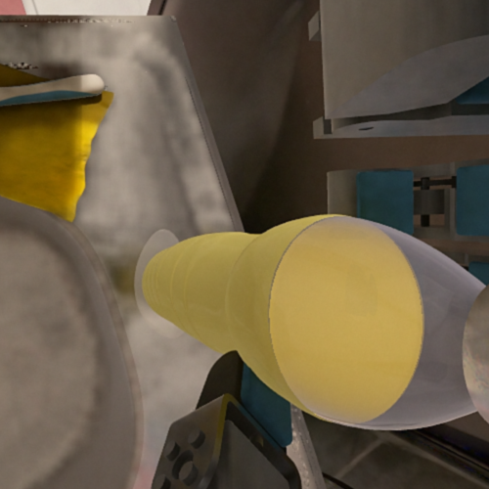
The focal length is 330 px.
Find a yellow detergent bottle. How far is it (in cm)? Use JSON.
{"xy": [390, 332], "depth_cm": 6.5}
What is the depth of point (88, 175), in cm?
27.1
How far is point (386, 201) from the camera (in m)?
0.110
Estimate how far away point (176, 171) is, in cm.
30.4
